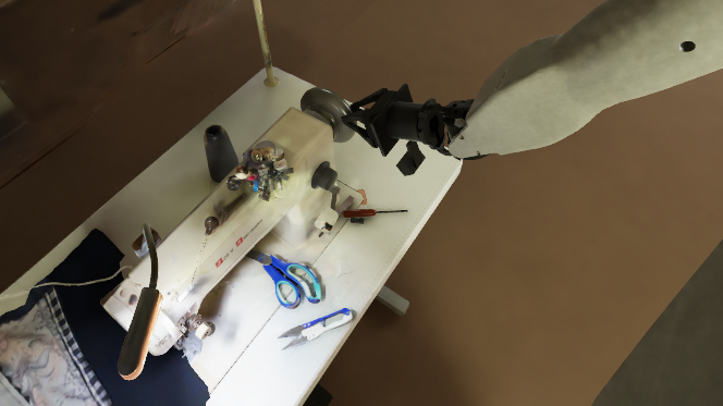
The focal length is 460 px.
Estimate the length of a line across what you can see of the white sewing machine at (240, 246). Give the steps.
Actual span ≈ 42.2 cm
Edges: (155, 355), (333, 130)
Span in the image = sqrt((333 - 155)^2 + (355 - 130)^2) = 287 px
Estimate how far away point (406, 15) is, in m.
2.59
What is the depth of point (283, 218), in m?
0.80
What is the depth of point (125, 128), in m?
2.19
